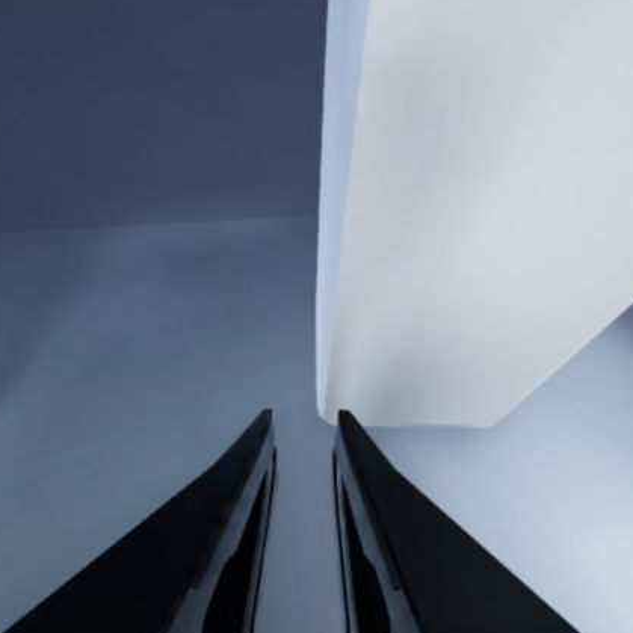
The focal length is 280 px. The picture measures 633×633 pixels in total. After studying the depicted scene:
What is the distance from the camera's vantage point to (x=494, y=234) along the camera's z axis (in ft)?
0.161

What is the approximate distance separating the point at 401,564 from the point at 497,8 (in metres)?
0.067

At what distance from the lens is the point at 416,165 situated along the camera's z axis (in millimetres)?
41

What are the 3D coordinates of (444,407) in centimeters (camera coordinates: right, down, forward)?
(4.4, 3.2, 9.3)

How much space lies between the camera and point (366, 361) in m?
0.075

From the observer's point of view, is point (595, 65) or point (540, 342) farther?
point (540, 342)

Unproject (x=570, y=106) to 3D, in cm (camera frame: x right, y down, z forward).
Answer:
(3.2, -2.6, 3.7)

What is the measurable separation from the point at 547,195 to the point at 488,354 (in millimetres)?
42

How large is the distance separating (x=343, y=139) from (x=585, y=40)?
0.093 feet

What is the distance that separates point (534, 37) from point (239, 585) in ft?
0.356

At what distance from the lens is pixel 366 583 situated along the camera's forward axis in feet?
0.208

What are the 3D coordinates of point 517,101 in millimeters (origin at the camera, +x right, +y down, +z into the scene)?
(25, -27, 37)

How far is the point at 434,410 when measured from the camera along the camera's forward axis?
0.311ft

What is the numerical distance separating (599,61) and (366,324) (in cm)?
4.9

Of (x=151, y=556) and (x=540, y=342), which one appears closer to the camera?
(x=151, y=556)

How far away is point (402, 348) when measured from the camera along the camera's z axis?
71mm

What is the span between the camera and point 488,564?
3.6cm

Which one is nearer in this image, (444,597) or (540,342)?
(444,597)

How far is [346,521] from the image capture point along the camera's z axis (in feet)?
0.238

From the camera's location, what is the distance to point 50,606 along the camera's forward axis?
30 millimetres
